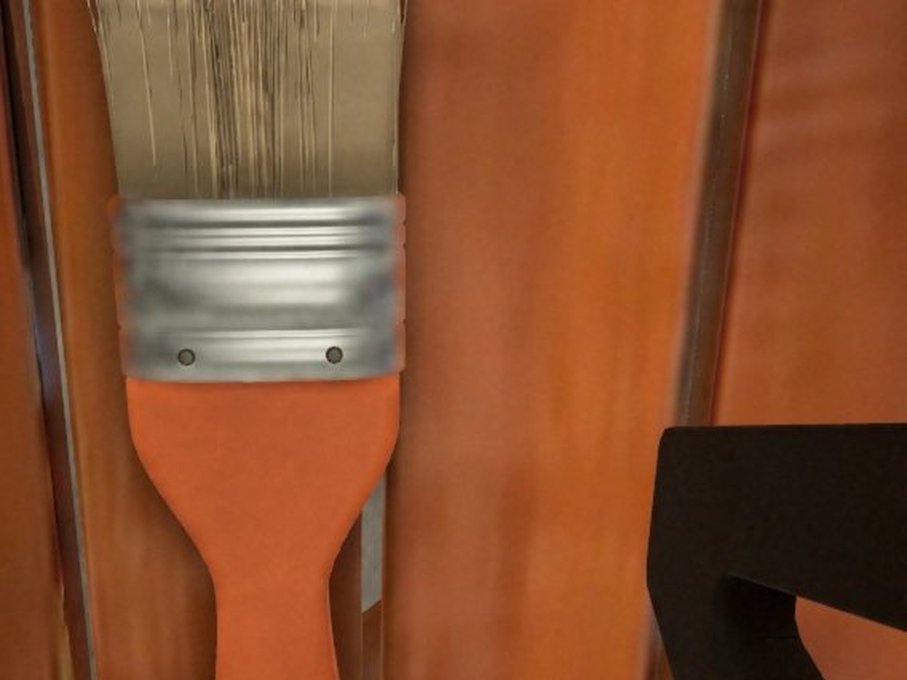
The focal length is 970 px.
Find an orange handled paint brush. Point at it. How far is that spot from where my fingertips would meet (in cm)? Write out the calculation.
Where the fingertips would meet: pixel (251, 504), depth: about 8.1 cm
Orange handled paint brush: pixel (243, 128), depth: about 11.2 cm
Forward = object depth - fingertip depth = 11.2 - 8.1 = 3.1 cm
Right of the fingertips: about -0.4 cm
Down from the fingertips: about -3.9 cm
Distance = sqrt(forward^2 + right^2 + down^2) = sqrt(3.1^2 + (-0.4)^2 + (-3.9)^2) = 5.0 cm
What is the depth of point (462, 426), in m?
0.13
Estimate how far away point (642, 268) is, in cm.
12.8
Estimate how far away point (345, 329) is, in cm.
11.9
